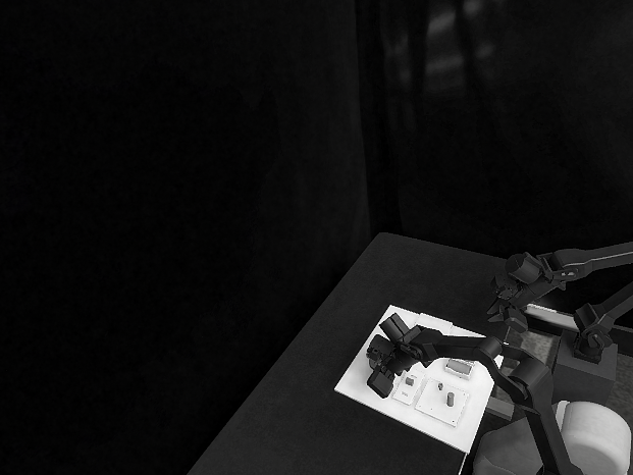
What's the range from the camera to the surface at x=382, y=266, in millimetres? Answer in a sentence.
I'd say 1693 mm.
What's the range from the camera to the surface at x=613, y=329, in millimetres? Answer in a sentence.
I'd say 2243 mm.
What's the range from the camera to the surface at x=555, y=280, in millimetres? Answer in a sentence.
I'd say 1101 mm.
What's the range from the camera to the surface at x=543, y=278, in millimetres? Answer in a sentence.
I'd say 1101 mm.
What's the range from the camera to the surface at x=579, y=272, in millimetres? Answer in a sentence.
I'd say 1064 mm.
